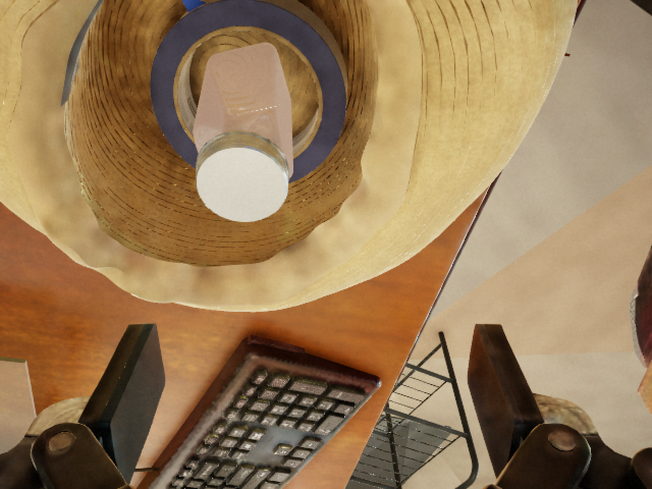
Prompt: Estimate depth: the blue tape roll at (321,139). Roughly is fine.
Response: 33 cm

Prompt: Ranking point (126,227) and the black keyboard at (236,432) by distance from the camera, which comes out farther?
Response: The black keyboard at (236,432)

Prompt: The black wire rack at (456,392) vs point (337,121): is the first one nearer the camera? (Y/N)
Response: N

